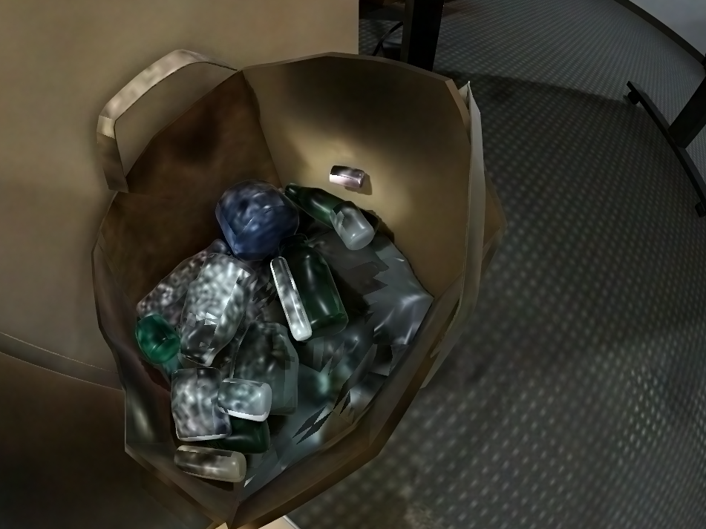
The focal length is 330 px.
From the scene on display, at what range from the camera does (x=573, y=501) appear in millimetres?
387

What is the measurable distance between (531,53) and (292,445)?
1375 millimetres

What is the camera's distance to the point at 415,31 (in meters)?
0.494

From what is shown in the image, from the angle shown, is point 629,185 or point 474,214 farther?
point 629,185

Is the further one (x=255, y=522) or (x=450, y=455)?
(x=450, y=455)

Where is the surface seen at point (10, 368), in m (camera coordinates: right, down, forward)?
(-0.272, 0.086, 0.157)

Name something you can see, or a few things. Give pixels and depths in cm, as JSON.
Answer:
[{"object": "blue bottle", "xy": [269, 218], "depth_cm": 24.8}]

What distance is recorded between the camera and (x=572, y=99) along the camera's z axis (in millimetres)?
833

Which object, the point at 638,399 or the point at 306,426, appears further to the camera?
the point at 638,399

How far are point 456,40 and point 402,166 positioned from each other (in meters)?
1.067

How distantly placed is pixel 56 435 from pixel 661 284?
1.041 metres

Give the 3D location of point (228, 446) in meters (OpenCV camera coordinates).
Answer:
(-0.081, 0.121, 0.188)

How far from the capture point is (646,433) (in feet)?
1.390

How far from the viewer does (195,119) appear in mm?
205

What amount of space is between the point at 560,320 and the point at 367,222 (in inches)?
19.62

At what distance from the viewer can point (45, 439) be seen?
0.142 metres

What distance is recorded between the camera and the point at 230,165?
0.889 ft

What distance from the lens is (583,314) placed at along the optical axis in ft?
1.758
